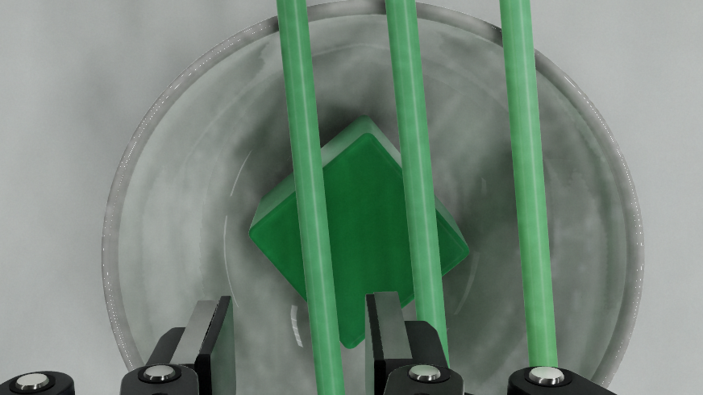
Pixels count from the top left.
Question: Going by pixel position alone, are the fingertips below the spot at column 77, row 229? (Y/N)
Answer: Y.

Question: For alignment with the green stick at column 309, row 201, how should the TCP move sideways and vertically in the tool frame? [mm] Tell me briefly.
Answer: Go 1 millimeter right and 14 millimeters up.

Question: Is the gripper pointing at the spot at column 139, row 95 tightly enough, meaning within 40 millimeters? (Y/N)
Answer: N

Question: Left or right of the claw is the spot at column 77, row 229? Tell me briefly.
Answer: I'm going with left.

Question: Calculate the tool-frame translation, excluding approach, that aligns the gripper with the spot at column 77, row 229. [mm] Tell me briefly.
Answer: Move the gripper 86 millimeters left and 18 millimeters down.

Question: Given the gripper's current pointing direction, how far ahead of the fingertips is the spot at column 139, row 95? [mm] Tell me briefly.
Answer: 156 millimeters from the fingertips.

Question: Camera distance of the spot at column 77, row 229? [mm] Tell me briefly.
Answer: 358 millimeters from the camera.

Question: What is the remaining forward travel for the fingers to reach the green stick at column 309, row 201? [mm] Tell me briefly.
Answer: 64 millimeters forward.

